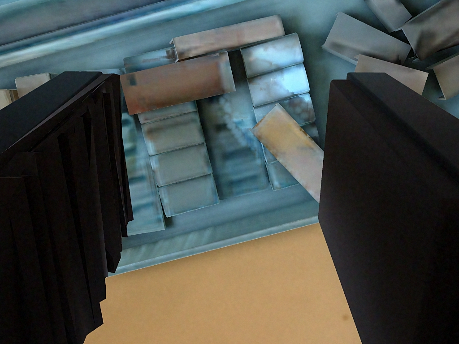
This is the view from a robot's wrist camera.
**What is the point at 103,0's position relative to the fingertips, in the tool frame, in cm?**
left 3.5 cm / up 2.1 cm / forward 6.5 cm

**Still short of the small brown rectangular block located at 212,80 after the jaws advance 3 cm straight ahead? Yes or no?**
yes

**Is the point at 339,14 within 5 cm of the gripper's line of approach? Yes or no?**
yes

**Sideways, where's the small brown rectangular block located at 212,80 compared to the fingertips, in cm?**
left 0.4 cm

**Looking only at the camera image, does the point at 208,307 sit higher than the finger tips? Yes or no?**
no

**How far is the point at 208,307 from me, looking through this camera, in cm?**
17.3 cm

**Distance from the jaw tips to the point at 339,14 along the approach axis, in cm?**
7.6 cm

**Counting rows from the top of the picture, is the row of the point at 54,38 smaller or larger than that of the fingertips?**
smaller

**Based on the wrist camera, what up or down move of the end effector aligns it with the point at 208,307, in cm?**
down 8.3 cm

